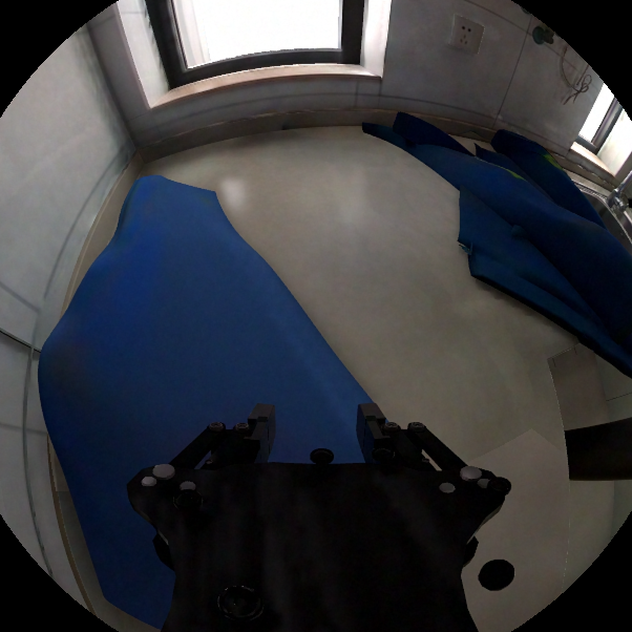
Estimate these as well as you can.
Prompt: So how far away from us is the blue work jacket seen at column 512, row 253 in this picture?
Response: 30.7 centimetres

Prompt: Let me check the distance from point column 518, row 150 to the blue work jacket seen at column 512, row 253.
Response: 35.7 centimetres

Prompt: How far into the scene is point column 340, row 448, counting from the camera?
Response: 17.0 centimetres

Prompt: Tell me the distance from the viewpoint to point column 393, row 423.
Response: 8.6 centimetres

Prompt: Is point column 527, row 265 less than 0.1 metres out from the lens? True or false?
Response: false

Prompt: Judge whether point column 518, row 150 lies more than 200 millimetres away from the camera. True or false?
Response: true

